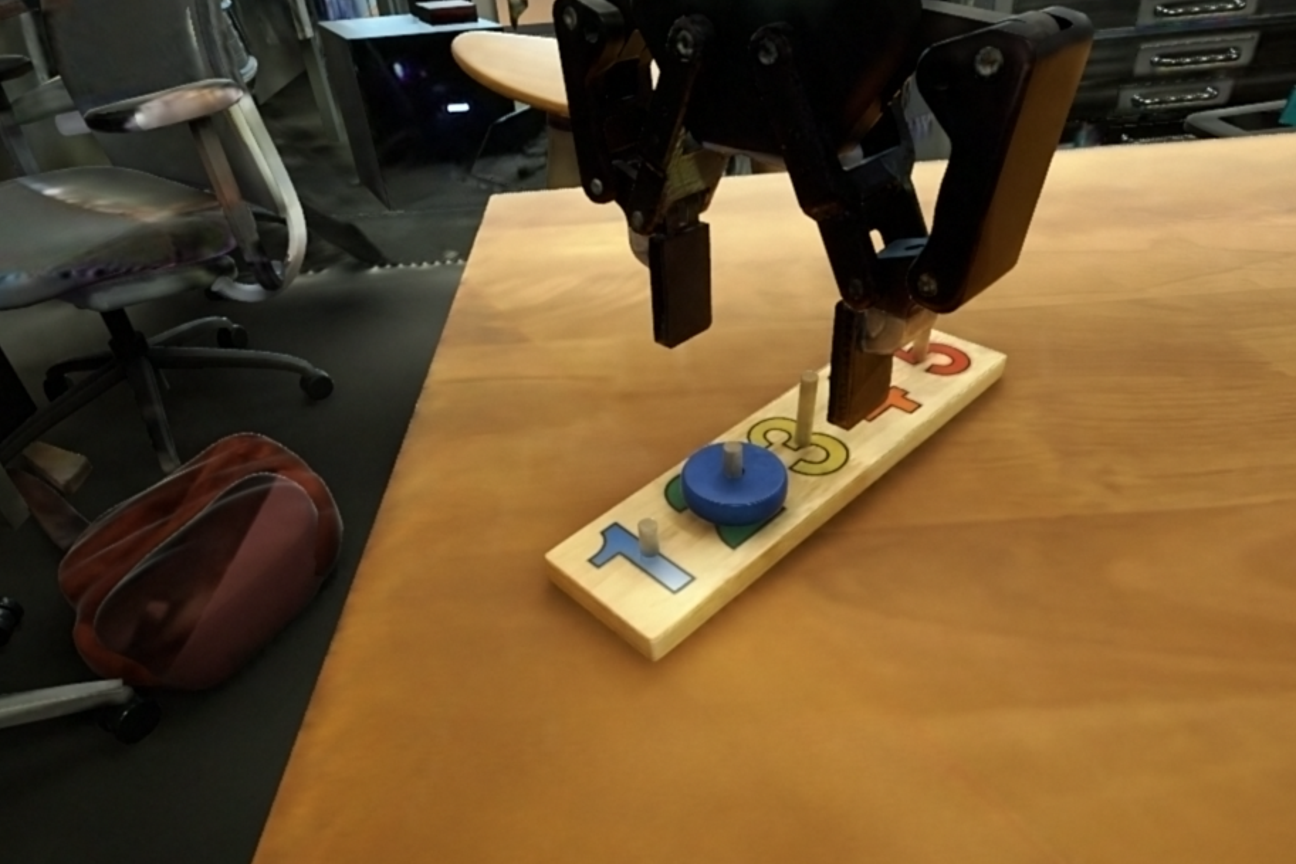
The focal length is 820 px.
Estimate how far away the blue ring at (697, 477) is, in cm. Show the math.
True size ≈ 3.8 cm
Opposite edges: (679, 483), (789, 483)
Apparent size = 789 - 679 = 110 px
Depth = focal length × true size / apparent size = 820 × 3.8 / 110 = 28.3 cm
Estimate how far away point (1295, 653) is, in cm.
23.9
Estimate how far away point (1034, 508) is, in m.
0.296
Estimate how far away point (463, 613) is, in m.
0.275
